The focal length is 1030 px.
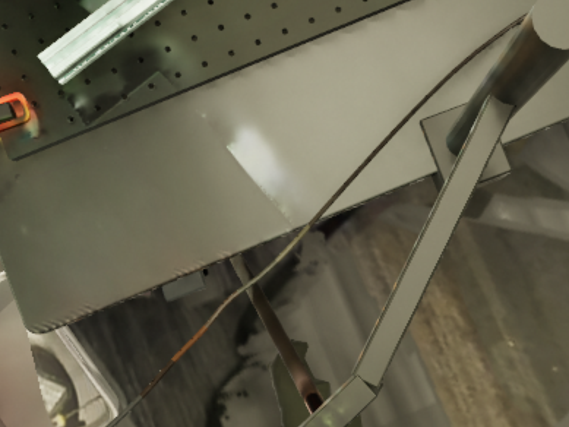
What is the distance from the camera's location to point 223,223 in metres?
0.90

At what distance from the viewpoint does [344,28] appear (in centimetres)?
90.7

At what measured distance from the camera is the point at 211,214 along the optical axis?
89.8cm

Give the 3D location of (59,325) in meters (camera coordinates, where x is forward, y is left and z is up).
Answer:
(0.897, 0.195, -0.097)

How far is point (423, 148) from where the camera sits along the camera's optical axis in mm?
894

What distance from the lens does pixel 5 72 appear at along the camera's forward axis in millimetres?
907

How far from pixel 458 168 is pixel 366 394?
0.493 ft

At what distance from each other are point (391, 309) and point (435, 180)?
31.6 cm

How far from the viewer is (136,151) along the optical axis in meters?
0.91

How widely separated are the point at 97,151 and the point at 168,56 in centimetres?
10.6

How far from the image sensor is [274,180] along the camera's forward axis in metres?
0.90

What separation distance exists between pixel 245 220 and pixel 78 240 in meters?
0.15

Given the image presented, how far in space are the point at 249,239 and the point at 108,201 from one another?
129mm

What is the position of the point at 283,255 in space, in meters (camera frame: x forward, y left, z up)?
(0.753, 0.001, -0.030)

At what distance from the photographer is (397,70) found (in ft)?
2.96

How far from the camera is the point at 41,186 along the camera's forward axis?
909mm

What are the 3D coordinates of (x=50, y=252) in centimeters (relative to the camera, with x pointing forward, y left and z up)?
(90.3, 20.5, -3.4)

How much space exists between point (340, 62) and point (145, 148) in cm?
18.8
